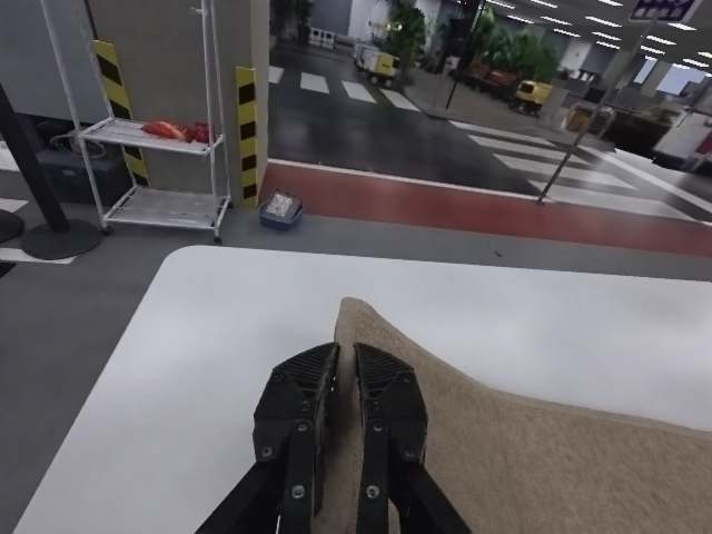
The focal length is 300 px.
Query: The rack at x=191, y=216: more than 9 feet from the lens or not? Yes or no?
Result: no
Query: From pixel x=259, y=478, how far is the rack at x=191, y=216? Use a full sentence.
Result: A straight line from pixel x=259, y=478 to the rack at x=191, y=216 would be 6.1 feet long.
Query: Judging from the image, how far is the post at x=68, y=243 from pixel x=78, y=482? Use a full sentence.
Result: Measured in 3D, the distance from the post at x=68, y=243 to pixel x=78, y=482 is 5.5 feet.
Query: What's the distance from my viewpoint to the snack bag at x=172, y=129? Use a full sentence.
Result: The camera is separated from the snack bag at x=172, y=129 by 4.8 feet.
